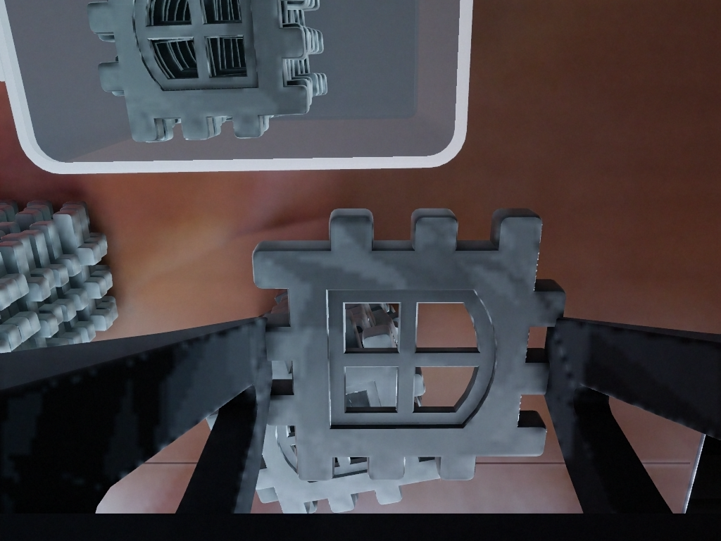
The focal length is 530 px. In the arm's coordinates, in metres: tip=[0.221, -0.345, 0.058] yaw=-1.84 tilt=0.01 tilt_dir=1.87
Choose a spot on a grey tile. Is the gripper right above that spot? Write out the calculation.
Grey tile: at (51, 241)
Going straight down, the gripper lands at: (384, 205)
Offset right in the image ≈ -0.123 m
Offset up in the image ≈ -0.009 m
Image right, in the arm's axes = (cos(yaw), sin(yaw)) = (cos(-1.84), sin(-1.84)) = (-0.266, -0.964)
Image up, in the arm's axes = (-sin(yaw), cos(yaw)) = (0.964, -0.266)
Move = offset right × image right + offset up × image up = -0.123 × (-0.266, -0.964) + (-0.009) × (0.964, -0.266) = (0.024, 0.121) m
New position = tip + move = (0.221, -0.345) + (0.024, 0.121) = (0.245, -0.224) m
Length of the move = √(0.024² + 0.121²) = 0.123 m
Lined up (within 0.02 m)? 0.123 ≥ 0.02, so no
